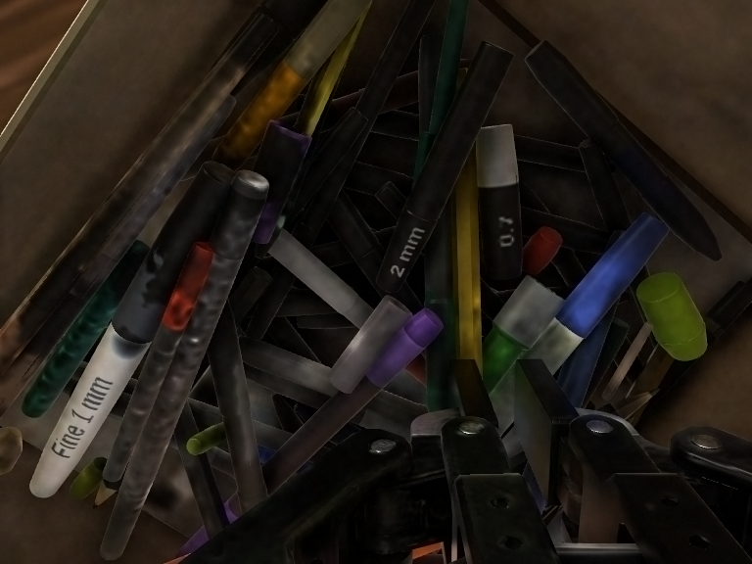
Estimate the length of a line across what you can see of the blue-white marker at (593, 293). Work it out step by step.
Physical size ≈ 1.1 cm
Endpoints: (580, 282), (610, 307)
Size in pixels = sqrt((610 - 580)^2 + (307 - 282)^2) = 39 px
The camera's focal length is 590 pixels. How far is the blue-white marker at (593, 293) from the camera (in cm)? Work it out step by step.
Distance = focal length * physical size / size in pixels = 590 * 1.1 / 39 = 16.6 cm
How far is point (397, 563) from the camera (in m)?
0.12
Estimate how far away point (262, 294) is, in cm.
17.9
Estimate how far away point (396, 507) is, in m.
0.12
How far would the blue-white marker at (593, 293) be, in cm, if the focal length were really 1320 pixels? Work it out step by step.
Distance = focal length * physical size / size in pixels = 1320 * 1.1 / 39 = 37.2 cm
